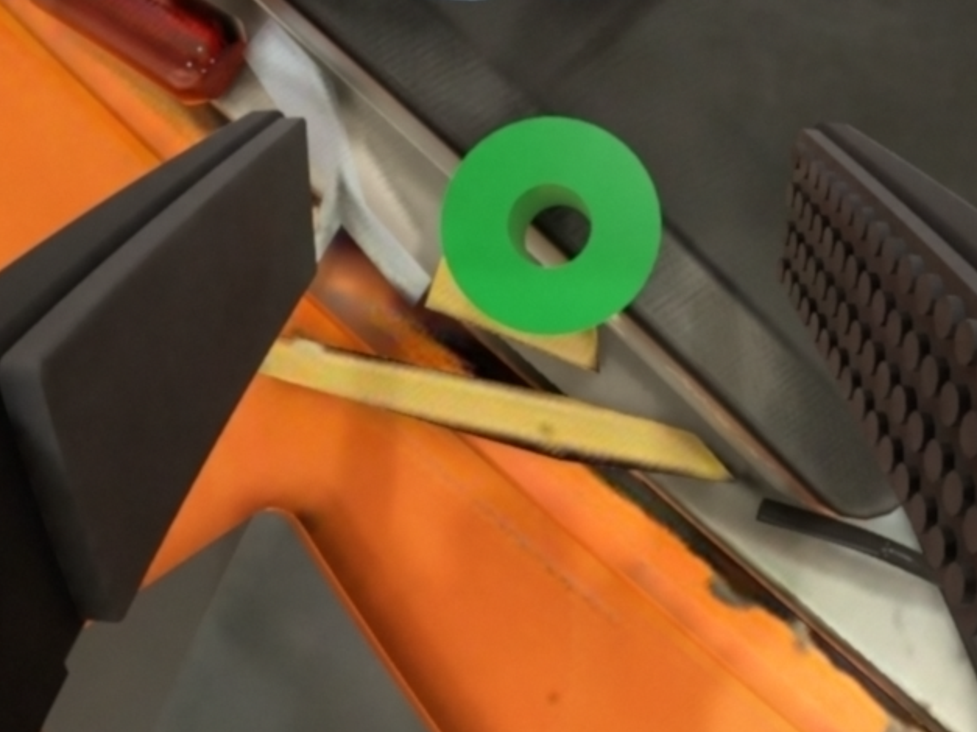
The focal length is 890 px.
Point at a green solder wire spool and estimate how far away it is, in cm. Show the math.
Position in the image: (476, 214)
Opposite edges: (472, 304), (627, 148)
Size in pixels = sqrt((627 - 472)^2 + (304 - 148)^2) = 220 px
True size ≈ 3.4 cm
Depth = focal length * true size / size in pixels = 890 * 3.4 / 220 = 13.8 cm
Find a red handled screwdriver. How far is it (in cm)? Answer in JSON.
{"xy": [200, 59], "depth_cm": 17.8}
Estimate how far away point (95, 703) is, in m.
0.17
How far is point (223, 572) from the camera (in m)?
0.18
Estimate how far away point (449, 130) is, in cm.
16.1
